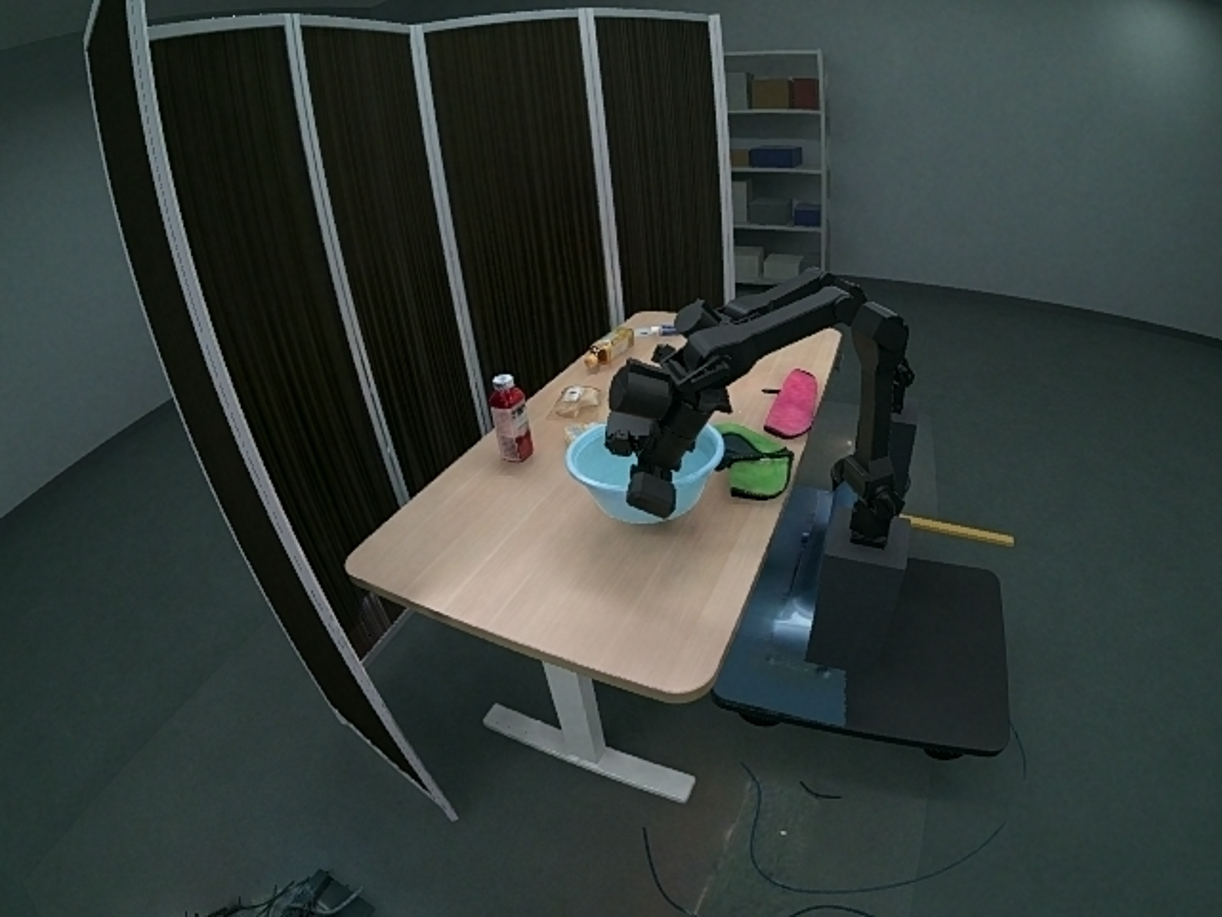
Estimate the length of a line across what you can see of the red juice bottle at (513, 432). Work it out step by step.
Actual size ≈ 15.9 cm
Edges: (504, 389), (519, 462)
Apparent size = √((519 - 504)² + (462 - 389)²) = 75 px
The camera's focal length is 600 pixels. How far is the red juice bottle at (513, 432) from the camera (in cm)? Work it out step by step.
Distance from the camera = focal length × actual size / apparent size = 600 × 15.9 / 75 = 127.2 cm
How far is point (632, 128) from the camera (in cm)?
189.2
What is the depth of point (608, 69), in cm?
174.1
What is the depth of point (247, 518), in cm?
91.8
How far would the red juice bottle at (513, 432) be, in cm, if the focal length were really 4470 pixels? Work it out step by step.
Distance from the camera = focal length × actual size / apparent size = 4470 × 15.9 / 75 = 947.6 cm
